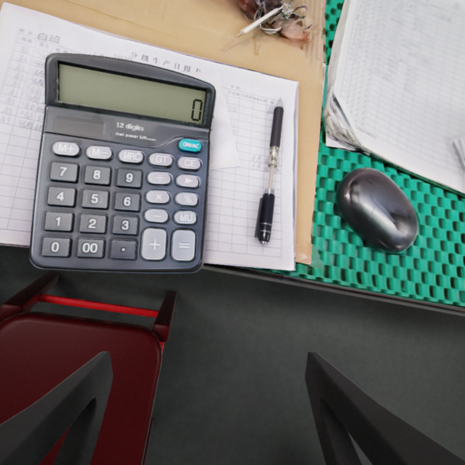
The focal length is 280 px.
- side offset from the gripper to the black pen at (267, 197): right: 0.049 m
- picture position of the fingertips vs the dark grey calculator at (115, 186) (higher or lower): lower
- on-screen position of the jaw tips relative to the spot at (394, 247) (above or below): below
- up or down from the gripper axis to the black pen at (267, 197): up
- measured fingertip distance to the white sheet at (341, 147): 0.275 m
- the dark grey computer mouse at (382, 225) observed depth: 0.268 m
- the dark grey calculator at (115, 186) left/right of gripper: left
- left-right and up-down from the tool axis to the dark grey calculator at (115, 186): left: 0.070 m / up: 0.046 m
